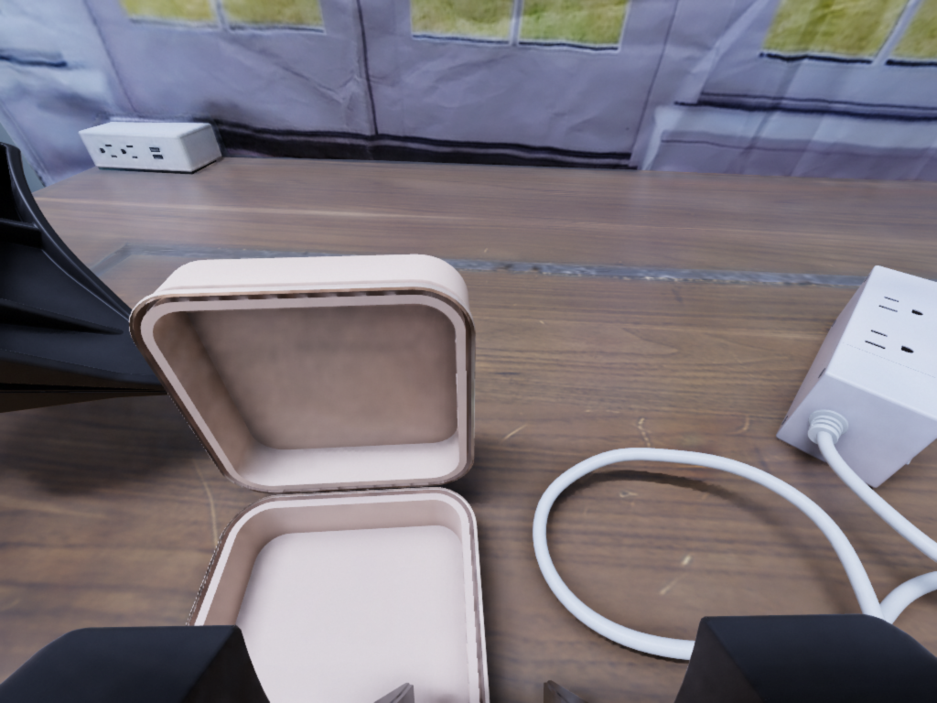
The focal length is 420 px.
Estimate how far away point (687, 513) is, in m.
0.197
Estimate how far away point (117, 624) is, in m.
0.162
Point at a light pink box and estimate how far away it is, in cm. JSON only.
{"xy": [301, 399], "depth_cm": 16.5}
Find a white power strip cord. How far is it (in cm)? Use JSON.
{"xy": [675, 646], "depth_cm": 14.5}
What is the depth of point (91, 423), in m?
0.237
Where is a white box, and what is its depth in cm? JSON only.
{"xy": [178, 153], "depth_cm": 52.9}
